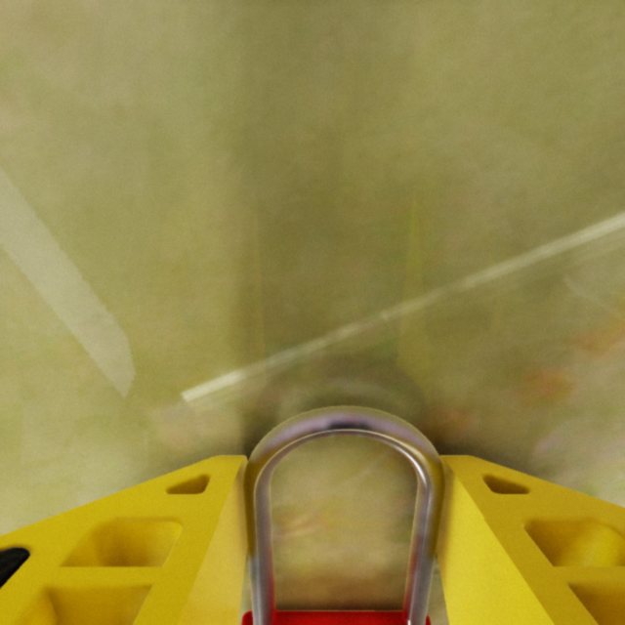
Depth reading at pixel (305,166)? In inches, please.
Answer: 2.7
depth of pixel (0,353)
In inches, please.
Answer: 3.2
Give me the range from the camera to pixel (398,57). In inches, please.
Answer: 2.4
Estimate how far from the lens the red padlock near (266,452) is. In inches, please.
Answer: 3.2
